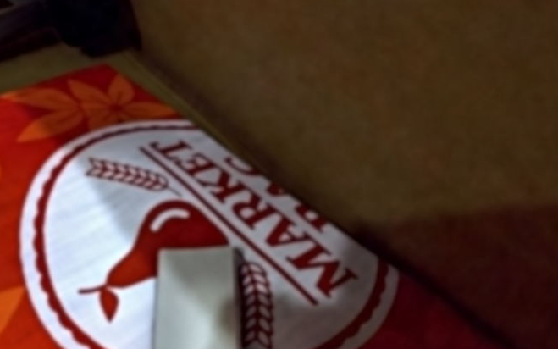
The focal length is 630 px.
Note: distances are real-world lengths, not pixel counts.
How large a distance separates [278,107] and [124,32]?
178mm

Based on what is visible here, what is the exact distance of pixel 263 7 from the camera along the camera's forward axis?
0.275 meters

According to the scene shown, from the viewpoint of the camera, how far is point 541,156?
0.193 metres

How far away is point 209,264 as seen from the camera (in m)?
0.247

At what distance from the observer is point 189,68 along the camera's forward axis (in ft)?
1.232

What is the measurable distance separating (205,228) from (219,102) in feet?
0.375

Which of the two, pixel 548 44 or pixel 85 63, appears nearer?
pixel 548 44

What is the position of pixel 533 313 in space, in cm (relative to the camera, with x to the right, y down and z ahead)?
(9.0, 5.0, 23.4)

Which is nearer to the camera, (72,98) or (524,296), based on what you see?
(524,296)

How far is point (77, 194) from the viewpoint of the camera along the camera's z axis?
0.893ft

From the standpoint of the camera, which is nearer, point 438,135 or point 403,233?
point 438,135

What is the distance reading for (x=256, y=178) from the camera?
312 mm

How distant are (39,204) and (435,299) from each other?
17.5 cm

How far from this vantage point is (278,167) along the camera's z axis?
0.346m

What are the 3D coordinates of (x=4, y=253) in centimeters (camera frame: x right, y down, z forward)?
(-11.2, 3.2, 24.7)

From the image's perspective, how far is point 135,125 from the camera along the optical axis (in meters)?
0.324

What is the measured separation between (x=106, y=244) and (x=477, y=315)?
0.510ft
